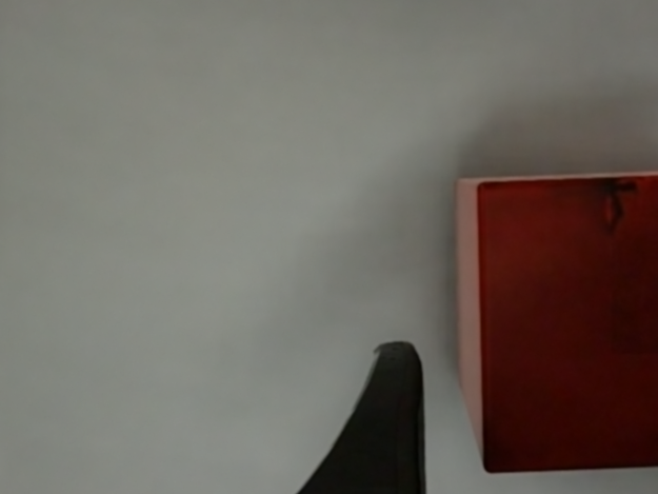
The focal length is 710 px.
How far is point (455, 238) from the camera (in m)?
0.161
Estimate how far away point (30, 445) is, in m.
0.168
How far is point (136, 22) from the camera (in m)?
0.156
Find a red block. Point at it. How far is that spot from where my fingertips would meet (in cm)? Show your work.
Where the fingertips would meet: at (641, 371), depth: about 12.2 cm
Red block: at (564, 380), depth: about 11.6 cm
Ahead = object depth - fingertip depth = 11.6 - 12.2 = -0.6 cm
Right of the fingertips: about -1.4 cm
Down from the fingertips: about 0.1 cm
Total distance = sqrt(ahead^2 + right^2 + down^2) = sqrt((-0.6)^2 + (-1.4)^2 + 0.1^2) = 1.5 cm
